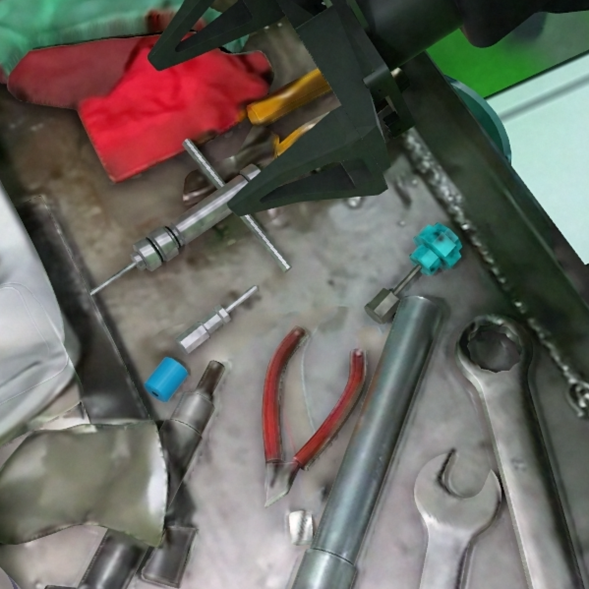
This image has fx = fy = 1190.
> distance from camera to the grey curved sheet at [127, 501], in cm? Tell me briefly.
61.6 centimeters, roughly.
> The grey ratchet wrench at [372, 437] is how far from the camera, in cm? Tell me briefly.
Depth: 63.7 centimeters.
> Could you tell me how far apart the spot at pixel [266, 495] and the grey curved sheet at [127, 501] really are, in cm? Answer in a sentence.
They're about 7.8 centimeters apart.
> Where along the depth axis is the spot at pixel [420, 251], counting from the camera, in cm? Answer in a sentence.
The camera is 69.6 centimeters from the spot at pixel [420, 251].
